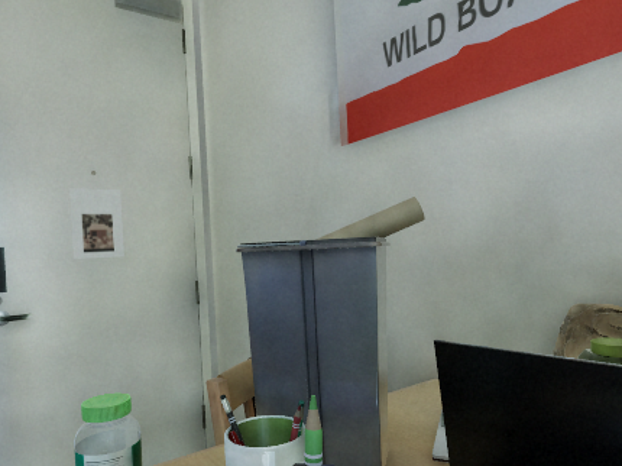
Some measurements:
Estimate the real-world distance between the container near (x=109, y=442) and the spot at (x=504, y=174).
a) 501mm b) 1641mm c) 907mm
c

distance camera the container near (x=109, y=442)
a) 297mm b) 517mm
b

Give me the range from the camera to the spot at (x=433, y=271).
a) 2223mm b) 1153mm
b

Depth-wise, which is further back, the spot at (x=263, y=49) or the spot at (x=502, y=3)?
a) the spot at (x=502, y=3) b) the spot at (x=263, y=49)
b

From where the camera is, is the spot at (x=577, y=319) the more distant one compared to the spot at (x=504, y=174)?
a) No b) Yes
a

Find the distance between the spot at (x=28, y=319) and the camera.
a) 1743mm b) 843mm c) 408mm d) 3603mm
a

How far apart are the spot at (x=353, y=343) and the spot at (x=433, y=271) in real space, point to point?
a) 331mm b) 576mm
b

